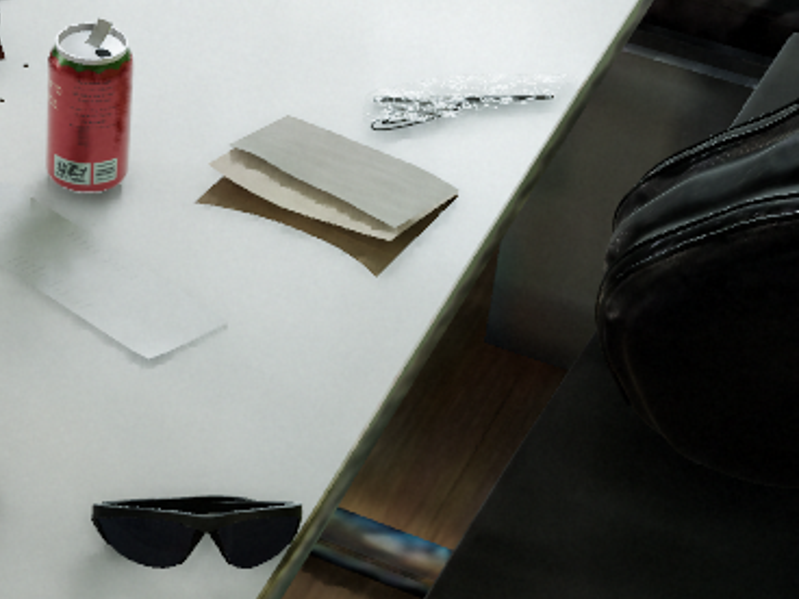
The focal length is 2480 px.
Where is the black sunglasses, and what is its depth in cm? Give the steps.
Position in the image: (250, 534)
Edges: (98, 531), (297, 531)
Span in pixels = 297 - 98 = 199 px
Physical span ≈ 12.9 cm
Depth = focal length * physical span / span in pixels = 2480 * 12.9 / 199 = 160.8 cm
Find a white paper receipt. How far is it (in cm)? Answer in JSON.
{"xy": [85, 289], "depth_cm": 182.8}
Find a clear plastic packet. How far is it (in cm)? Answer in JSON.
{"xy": [457, 103], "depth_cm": 204.4}
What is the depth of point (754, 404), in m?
1.898
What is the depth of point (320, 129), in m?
2.016
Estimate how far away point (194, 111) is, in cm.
203.7
